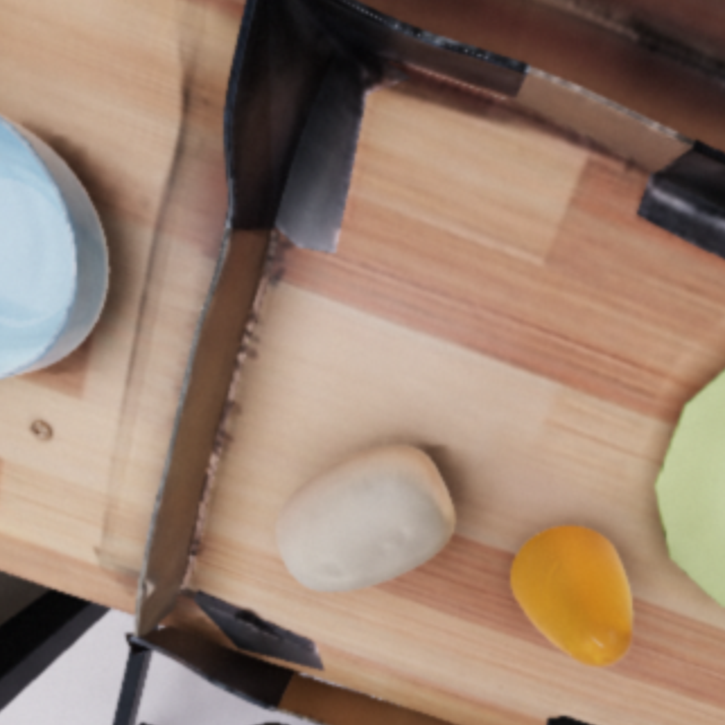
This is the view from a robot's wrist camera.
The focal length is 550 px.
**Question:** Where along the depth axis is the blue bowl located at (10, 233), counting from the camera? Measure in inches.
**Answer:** approximately 7 inches

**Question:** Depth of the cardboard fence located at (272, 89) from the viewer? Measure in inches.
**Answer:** approximately 6 inches

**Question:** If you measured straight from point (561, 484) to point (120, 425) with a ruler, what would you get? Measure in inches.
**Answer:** approximately 6 inches

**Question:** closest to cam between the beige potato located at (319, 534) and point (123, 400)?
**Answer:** the beige potato located at (319, 534)

